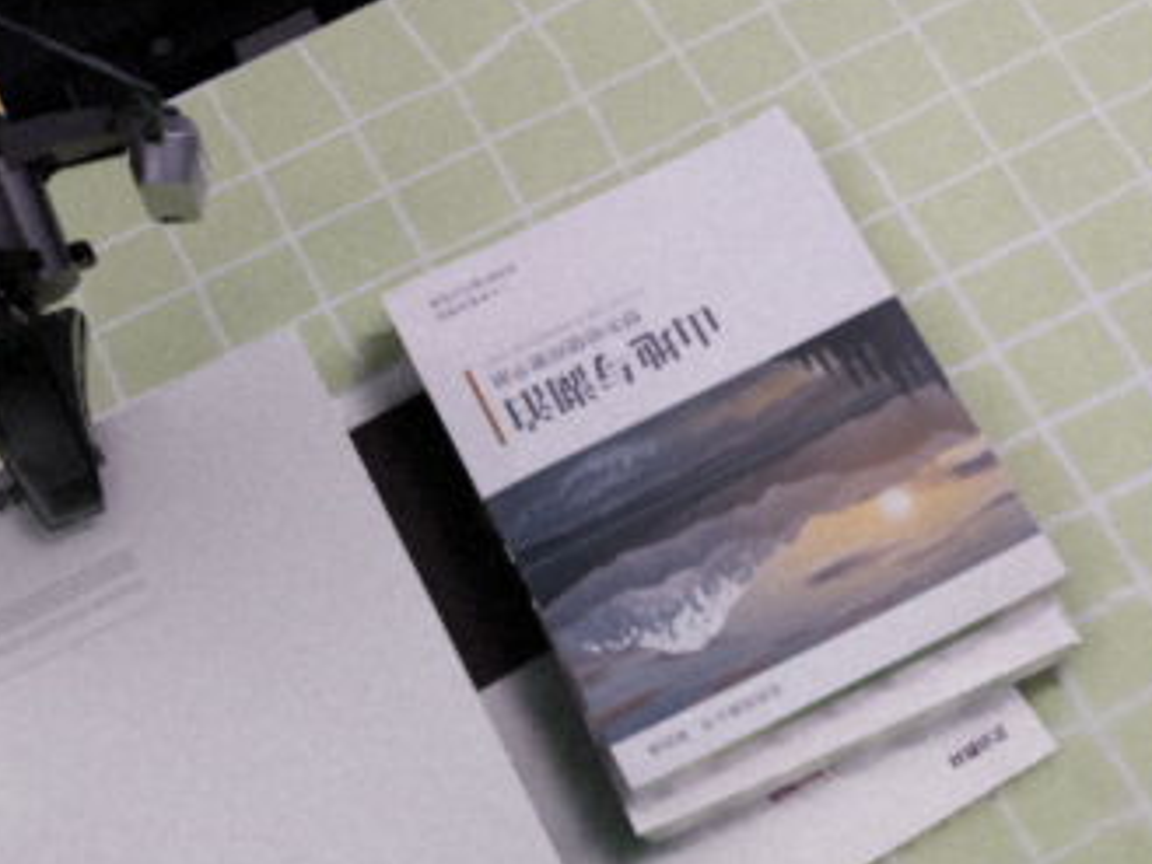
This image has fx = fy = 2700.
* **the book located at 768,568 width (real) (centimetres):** 18.6
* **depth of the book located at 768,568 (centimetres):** 104.6
